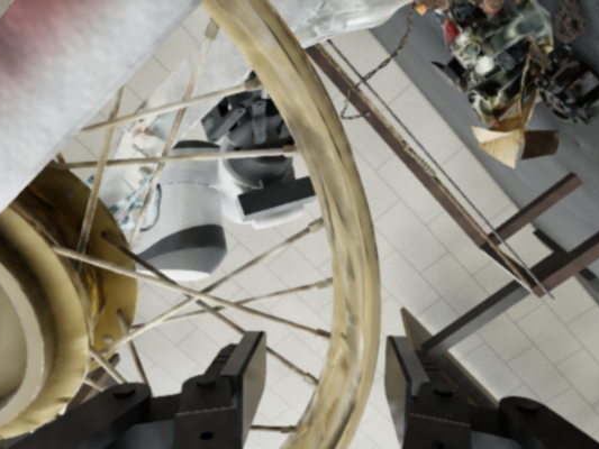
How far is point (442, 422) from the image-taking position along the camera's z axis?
0.269 ft

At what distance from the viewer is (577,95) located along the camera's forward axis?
16.38 inches

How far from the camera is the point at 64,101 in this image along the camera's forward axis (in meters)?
0.097

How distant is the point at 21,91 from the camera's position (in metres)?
0.097

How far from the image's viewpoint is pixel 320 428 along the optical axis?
0.630 ft

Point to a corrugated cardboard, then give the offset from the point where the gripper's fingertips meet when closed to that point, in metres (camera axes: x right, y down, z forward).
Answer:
[495, 145], offset (0.248, -0.154, 0.383)

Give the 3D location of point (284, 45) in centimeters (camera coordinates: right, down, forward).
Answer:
(-0.5, -5.8, 13.5)

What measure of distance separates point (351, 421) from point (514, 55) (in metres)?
0.470

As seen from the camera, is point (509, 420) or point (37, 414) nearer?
point (509, 420)

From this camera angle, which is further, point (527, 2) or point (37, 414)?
point (527, 2)

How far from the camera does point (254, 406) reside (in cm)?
13.3

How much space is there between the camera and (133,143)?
236 millimetres

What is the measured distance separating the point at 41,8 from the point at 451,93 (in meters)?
1.332

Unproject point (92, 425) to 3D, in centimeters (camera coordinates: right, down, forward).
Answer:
(-4.3, 4.3, 9.0)

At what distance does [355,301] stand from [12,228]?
0.133 meters

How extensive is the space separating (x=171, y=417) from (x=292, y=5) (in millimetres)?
178

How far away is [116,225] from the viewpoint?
20.2cm

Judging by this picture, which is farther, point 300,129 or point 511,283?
point 511,283
